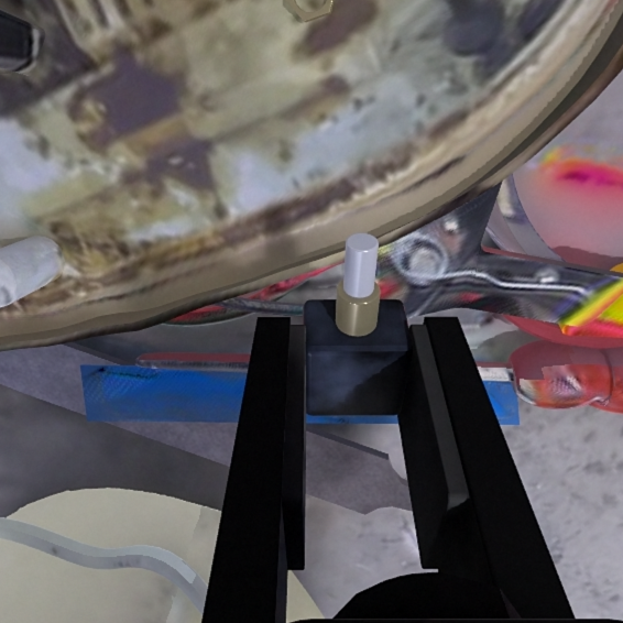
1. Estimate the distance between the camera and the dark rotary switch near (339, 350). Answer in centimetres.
9.2 cm
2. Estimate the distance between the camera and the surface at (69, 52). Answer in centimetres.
12.3 cm
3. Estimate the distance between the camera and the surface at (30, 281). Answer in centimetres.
13.8 cm
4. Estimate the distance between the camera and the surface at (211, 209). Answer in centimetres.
13.9 cm
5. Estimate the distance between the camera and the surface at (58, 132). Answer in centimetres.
13.2 cm
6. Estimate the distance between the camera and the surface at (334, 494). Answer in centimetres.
20.8 cm
